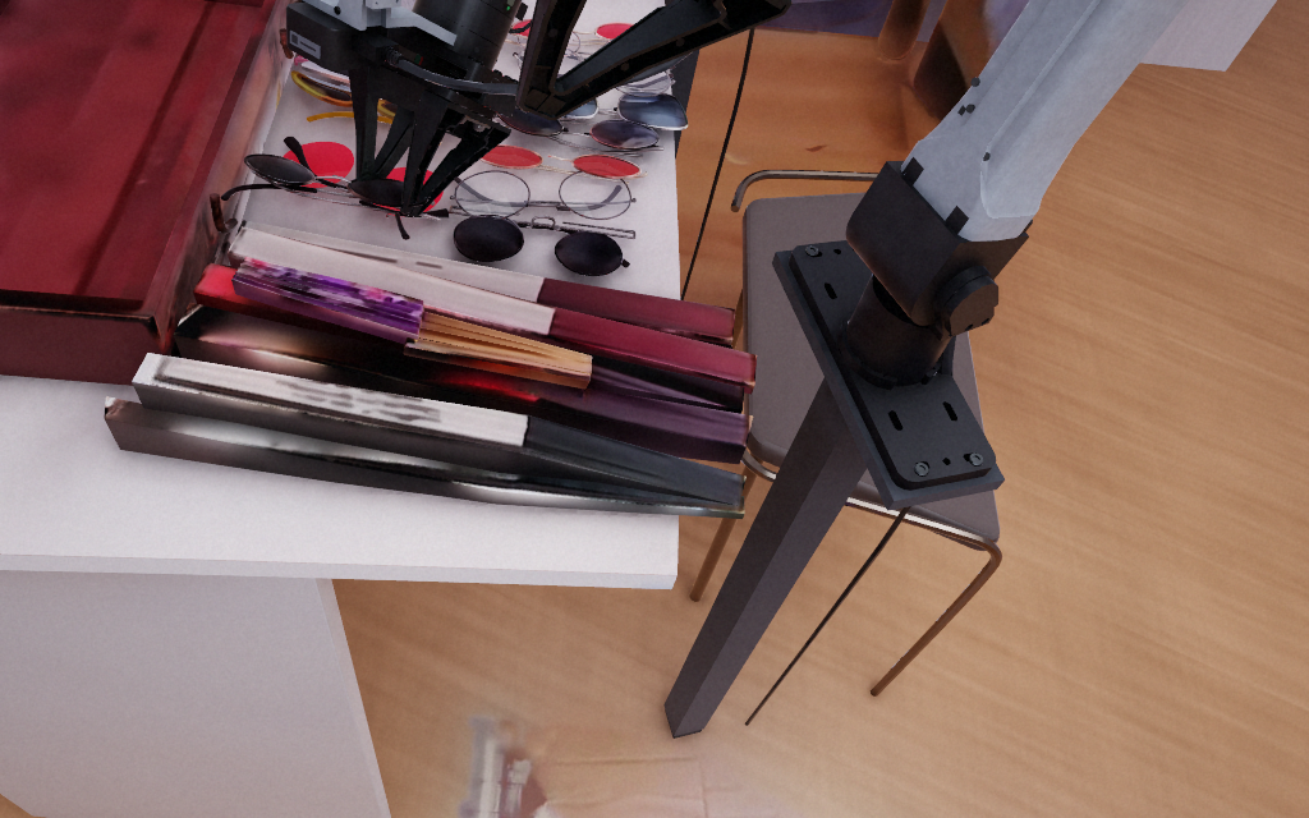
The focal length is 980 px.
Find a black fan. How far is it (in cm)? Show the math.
Position in the image: (393, 473)
Endpoints: (106, 422), (714, 517)
Size in the image = √((714 - 106)² + (517 - 422)²) = 615 px
Real size ≈ 33.9 cm
Depth = focal length × real size / size in the image = 980 × 33.9 / 615 = 54.0 cm
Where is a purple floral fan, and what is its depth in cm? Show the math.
Position in the image: (572, 368)
Endpoints: (237, 269), (587, 384)
Size in the image = √((587 - 237)² + (384 - 269)²) = 368 px
Real size ≈ 20.3 cm
Depth = focal length × real size / size in the image = 980 × 20.3 / 368 = 54.1 cm
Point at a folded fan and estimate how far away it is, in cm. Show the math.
Position in the image: (449, 432)
Endpoints: (131, 381), (745, 482)
Size in the image = √((745 - 131)² + (482 - 381)²) = 622 px
Real size ≈ 34.2 cm
Depth = focal length × real size / size in the image = 980 × 34.2 / 622 = 53.9 cm
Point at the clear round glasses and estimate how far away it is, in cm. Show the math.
Position in the image: (472, 193)
Endpoints: (454, 194), (631, 194)
Size in the image = 631 - 454 = 177 px
Real size ≈ 12.8 cm
Depth = focal length × real size / size in the image = 980 × 12.8 / 177 = 70.9 cm
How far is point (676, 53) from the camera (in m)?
0.288
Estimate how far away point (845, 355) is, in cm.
64.1
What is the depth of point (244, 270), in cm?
53.7
